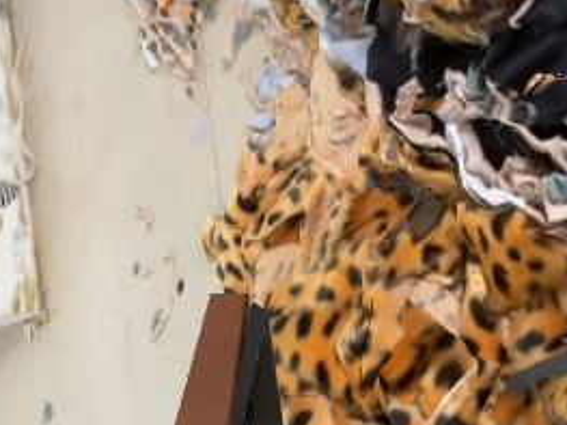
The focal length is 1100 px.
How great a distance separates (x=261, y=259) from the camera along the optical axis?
728 millimetres

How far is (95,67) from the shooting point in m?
1.073

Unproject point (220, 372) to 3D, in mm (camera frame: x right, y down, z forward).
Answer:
(-6, 16, 116)

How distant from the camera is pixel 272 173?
77.2cm

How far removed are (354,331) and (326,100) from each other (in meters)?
0.186

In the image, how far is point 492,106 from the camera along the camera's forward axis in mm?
514

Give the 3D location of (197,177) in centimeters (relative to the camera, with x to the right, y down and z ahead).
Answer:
(-7.1, -2.9, 92.6)

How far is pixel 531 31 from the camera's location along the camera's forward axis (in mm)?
505

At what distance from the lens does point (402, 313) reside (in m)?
0.618

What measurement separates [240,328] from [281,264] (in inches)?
23.30

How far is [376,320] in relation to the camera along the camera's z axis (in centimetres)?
60.7

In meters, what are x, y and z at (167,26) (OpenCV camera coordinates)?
(-0.099, -0.158, 0.943)

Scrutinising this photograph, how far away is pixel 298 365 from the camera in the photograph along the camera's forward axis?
25.20 inches

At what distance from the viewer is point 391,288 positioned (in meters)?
0.617

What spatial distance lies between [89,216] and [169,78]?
0.652ft
